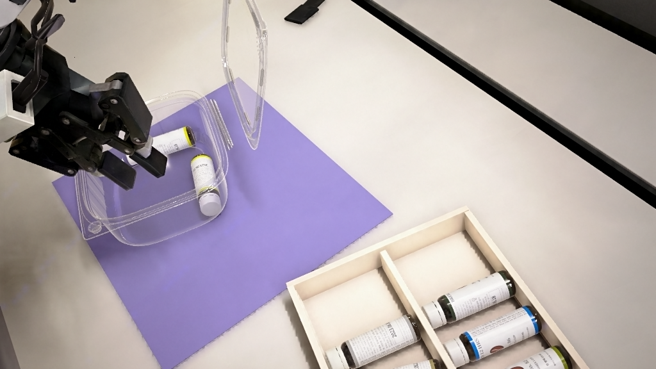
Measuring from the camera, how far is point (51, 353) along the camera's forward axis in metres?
0.675

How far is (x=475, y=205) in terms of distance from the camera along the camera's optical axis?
0.696 m

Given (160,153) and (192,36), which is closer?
(160,153)

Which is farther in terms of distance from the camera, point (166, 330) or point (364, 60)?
point (364, 60)

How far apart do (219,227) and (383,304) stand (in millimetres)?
202

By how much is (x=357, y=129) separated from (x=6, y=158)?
1.468 ft

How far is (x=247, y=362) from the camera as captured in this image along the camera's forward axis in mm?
625

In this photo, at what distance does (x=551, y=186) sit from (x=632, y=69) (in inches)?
7.63

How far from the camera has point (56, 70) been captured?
0.554 metres

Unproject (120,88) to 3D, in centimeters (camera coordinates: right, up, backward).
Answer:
(-16.3, 7.6, -56.6)

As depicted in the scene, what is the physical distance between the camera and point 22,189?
0.853 metres

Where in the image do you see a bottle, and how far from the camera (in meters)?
(369,341), 0.585 meters

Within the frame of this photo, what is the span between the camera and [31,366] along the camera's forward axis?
67.0cm

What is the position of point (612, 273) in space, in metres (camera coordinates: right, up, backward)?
(0.242, -0.076, -0.613)

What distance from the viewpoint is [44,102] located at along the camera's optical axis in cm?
54.9

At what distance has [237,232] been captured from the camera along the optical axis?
0.731 meters

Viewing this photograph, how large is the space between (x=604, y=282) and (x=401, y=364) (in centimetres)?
18.5

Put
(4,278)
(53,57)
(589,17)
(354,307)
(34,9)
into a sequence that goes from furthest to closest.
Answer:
(34,9)
(589,17)
(4,278)
(354,307)
(53,57)
